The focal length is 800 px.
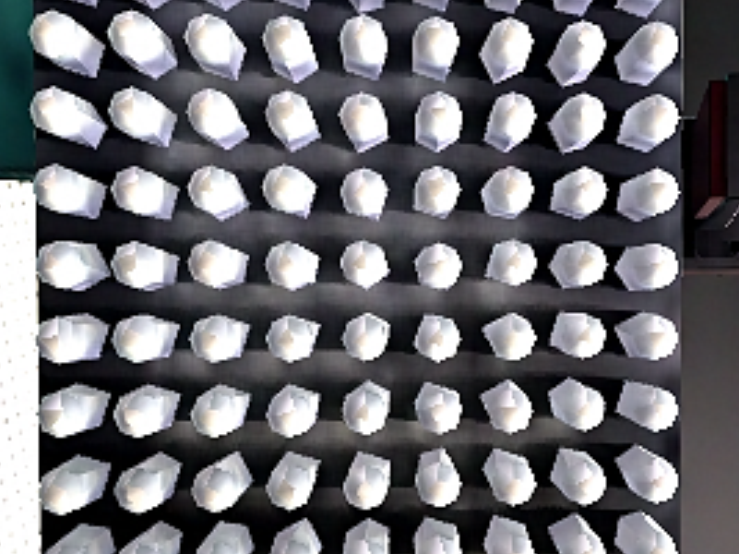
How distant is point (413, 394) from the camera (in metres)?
0.085

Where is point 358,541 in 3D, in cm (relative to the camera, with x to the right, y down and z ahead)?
(-0.1, 2.6, 7.7)

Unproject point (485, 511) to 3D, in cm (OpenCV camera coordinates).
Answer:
(1.3, 2.5, 8.4)

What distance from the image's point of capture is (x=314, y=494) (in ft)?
0.279

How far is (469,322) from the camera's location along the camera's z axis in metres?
0.085

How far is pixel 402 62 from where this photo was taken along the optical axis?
86 millimetres

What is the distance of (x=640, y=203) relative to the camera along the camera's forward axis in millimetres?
77

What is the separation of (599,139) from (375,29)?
26 mm

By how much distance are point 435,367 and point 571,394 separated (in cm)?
1.5

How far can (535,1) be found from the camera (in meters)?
0.085

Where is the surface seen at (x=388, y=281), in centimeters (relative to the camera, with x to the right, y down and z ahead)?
(0.3, 0.1, 8.5)

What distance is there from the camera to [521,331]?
76mm

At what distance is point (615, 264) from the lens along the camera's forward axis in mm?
84

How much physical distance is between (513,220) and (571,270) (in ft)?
0.035

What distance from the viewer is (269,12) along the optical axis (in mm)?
87
